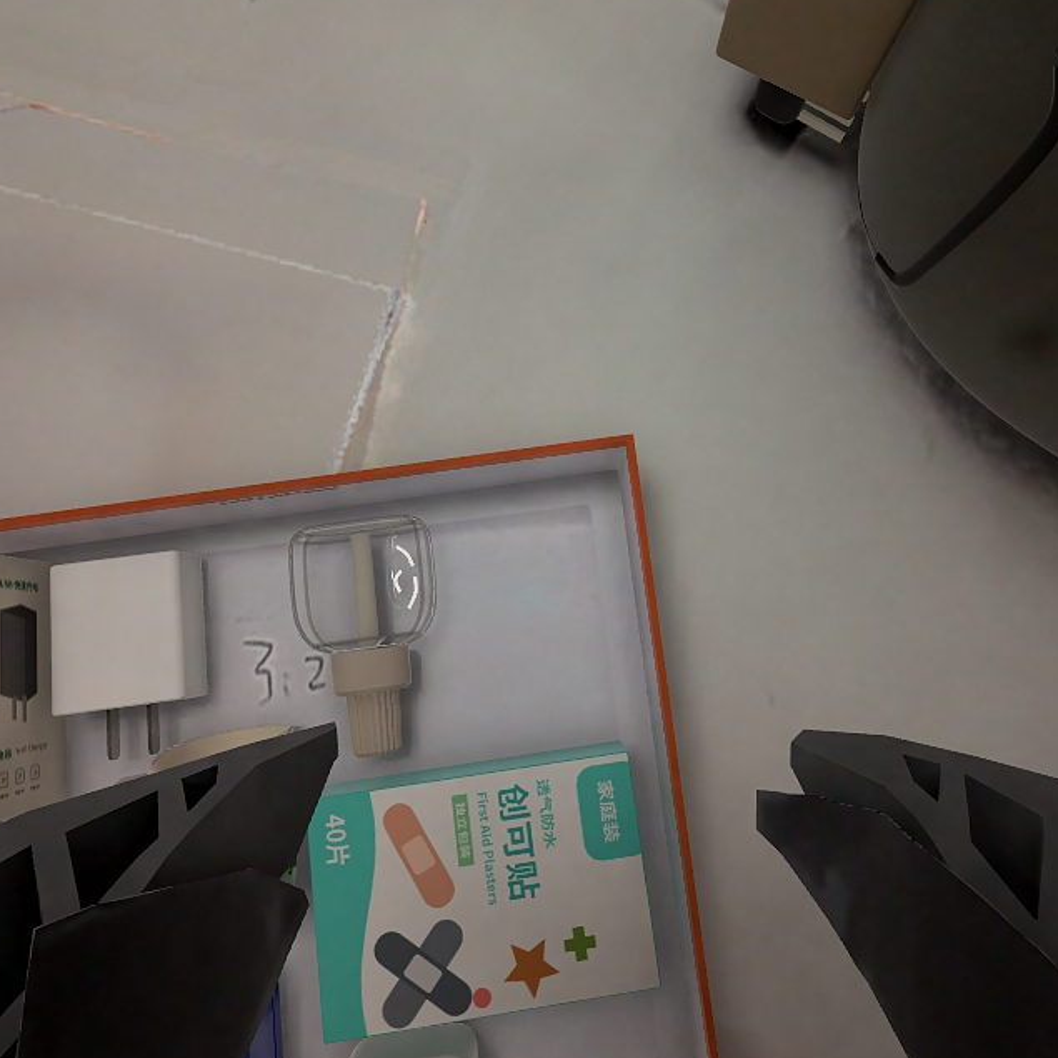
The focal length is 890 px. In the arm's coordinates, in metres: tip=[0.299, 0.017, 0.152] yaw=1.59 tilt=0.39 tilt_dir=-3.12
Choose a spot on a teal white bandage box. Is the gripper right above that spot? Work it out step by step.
Teal white bandage box: pixel (568, 895)
Going straight down, the gripper lands at: (557, 696)
Error right in the picture ≈ 0.003 m
Error up in the picture ≈ -0.054 m
Picture right, in the arm's axes = (cos(yaw), sin(yaw)) = (cos(1.59), sin(1.59)) = (-0.019, 1.000)
Picture up, in the arm's axes = (-sin(yaw), cos(yaw)) = (-1.000, -0.019)
Move = error right × picture right + error up × picture up = 0.003 × (-0.019, 1.000) + (-0.054) × (-1.000, -0.019) = (0.054, 0.004) m
Goal = tip + move = (0.299, 0.017) + (0.054, 0.004) = (0.353, 0.021) m
Length of the move = √(0.054² + 0.004²) = 0.054 m
Lined up (within 0.02 m)? 0.054 ≥ 0.02, so no
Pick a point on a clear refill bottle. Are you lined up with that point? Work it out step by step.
Clear refill bottle: pixel (372, 570)
Going straight down, the gripper lands at: (557, 696)
Error right in the picture ≈ -0.058 m
Error up in the picture ≈ 0.042 m
Picture right, in the arm's axes = (cos(yaw), sin(yaw)) = (cos(1.59), sin(1.59)) = (-0.019, 1.000)
Picture up, in the arm's axes = (-sin(yaw), cos(yaw)) = (-1.000, -0.019)
Move = error right × picture right + error up × picture up = -0.058 × (-0.019, 1.000) + 0.042 × (-1.000, -0.019) = (-0.041, -0.059) m
Goal = tip + move = (0.299, 0.017) + (-0.041, -0.059) = (0.258, -0.042) m
Length of the move = √((-0.041)² + (-0.059)²) = 0.072 m
Lined up (within 0.02 m)? 0.072 ≥ 0.02, so no
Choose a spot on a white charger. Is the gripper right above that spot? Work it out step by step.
White charger: pixel (132, 622)
Going straight down, the gripper lands at: (557, 696)
Error right in the picture ≈ -0.134 m
Error up in the picture ≈ 0.028 m
Picture right, in the arm's axes = (cos(yaw), sin(yaw)) = (cos(1.59), sin(1.59)) = (-0.019, 1.000)
Picture up, in the arm's axes = (-sin(yaw), cos(yaw)) = (-1.000, -0.019)
Move = error right × picture right + error up × picture up = -0.134 × (-0.019, 1.000) + 0.028 × (-1.000, -0.019) = (-0.025, -0.135) m
Goal = tip + move = (0.299, 0.017) + (-0.025, -0.135) = (0.274, -0.118) m
Length of the move = √((-0.025)² + (-0.135)²) = 0.137 m
Lined up (within 0.02 m)? 0.137 ≥ 0.02, so no
